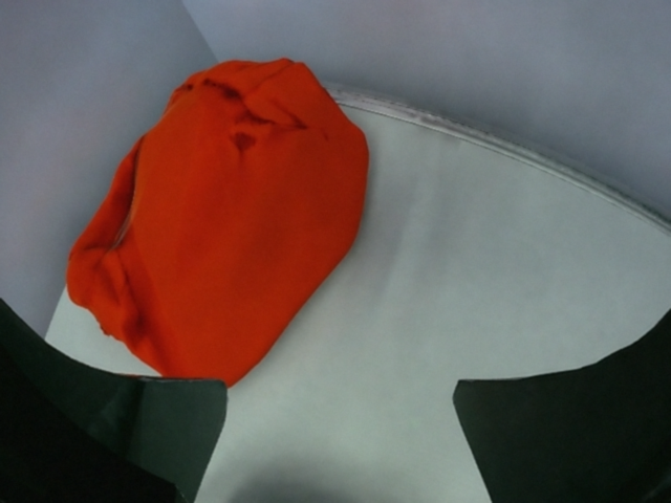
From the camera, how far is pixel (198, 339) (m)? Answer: 0.215 m
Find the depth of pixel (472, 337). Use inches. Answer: 8.6 in
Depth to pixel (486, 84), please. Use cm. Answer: 27.9 cm
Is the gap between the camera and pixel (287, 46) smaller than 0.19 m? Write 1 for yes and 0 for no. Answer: 0
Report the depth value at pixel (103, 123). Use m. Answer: 0.312 m
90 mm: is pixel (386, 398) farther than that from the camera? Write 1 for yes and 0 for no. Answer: 1
